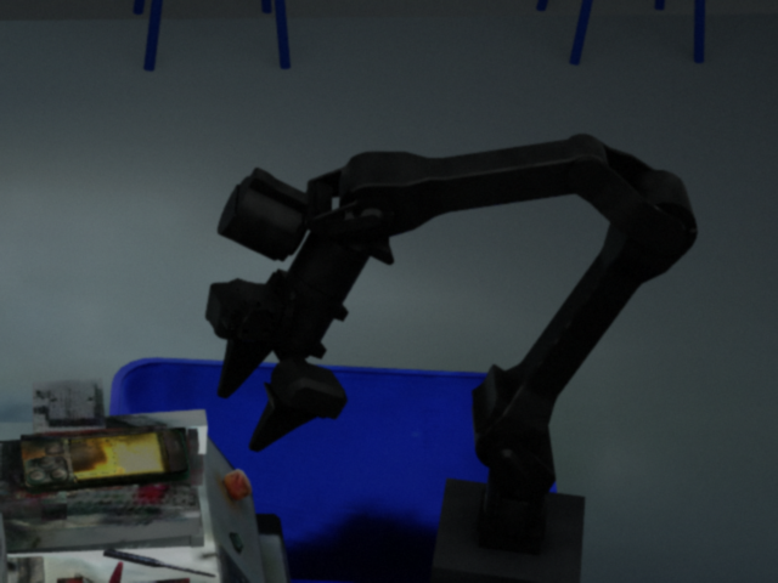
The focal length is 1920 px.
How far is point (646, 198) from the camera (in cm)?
165.1
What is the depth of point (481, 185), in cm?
163.7
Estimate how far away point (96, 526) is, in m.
1.819
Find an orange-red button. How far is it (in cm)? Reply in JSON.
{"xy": [231, 481], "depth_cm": 201.8}
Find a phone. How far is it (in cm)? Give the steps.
Position in the image: (107, 454)
Endpoints: (23, 468), (187, 453)
Apparent size = √((187 − 23)² + (468 − 453)²) = 165 px
True size ≈ 15.7 cm
Distance from the camera = focal length × true size / apparent size = 1920 × 15.7 / 165 = 182.7 cm
